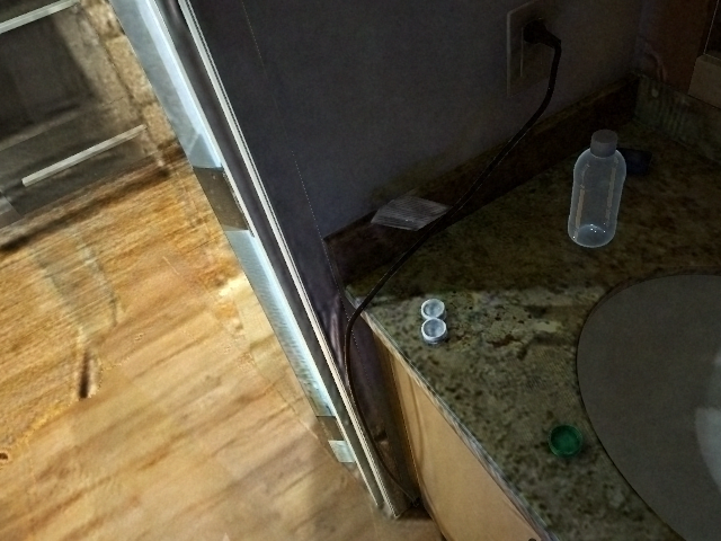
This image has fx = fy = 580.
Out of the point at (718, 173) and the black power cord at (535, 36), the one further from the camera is the point at (718, 173).
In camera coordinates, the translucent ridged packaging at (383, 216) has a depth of 741 mm.
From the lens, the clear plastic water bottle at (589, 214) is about 719 mm away.
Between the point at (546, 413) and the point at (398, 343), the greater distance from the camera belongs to the point at (398, 343).
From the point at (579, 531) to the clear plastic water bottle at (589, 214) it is 371 mm.
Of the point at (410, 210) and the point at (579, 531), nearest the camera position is the point at (579, 531).
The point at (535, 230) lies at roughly 804 mm from the camera.
